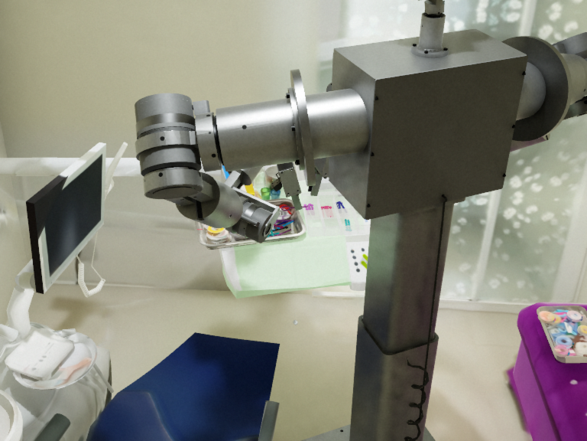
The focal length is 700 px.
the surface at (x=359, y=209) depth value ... 137 centimetres
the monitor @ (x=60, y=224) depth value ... 189 centimetres
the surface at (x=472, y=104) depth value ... 132 centimetres
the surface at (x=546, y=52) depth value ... 141 centimetres
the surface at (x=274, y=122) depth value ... 126 centimetres
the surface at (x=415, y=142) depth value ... 131 centimetres
